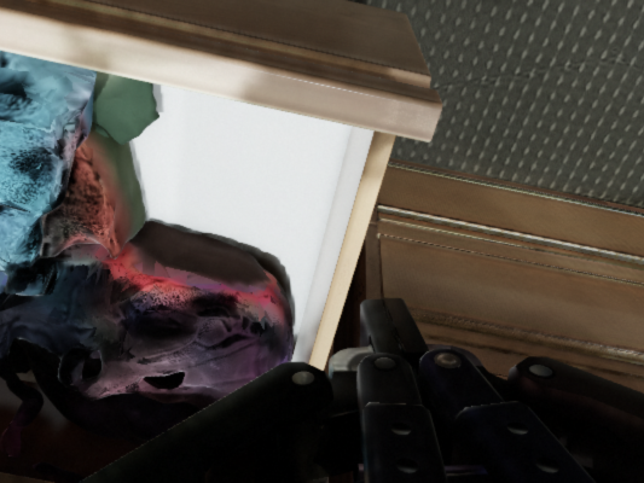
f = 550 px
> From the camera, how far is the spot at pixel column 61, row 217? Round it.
The spot at pixel column 61, row 217 sits 0.41m from the camera.
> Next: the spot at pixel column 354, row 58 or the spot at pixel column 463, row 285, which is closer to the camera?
Between the spot at pixel column 354, row 58 and the spot at pixel column 463, row 285, the one that comes first in depth is the spot at pixel column 354, row 58.
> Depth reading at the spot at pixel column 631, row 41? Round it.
The range from the camera to the spot at pixel column 631, row 41 is 0.93m.
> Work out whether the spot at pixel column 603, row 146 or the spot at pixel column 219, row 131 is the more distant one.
In this photo, of the spot at pixel column 603, row 146 and the spot at pixel column 219, row 131, the more distant one is the spot at pixel column 603, row 146.
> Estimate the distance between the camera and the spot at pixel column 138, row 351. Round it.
Relative to the camera, the spot at pixel column 138, row 351 sits at a depth of 0.41m.
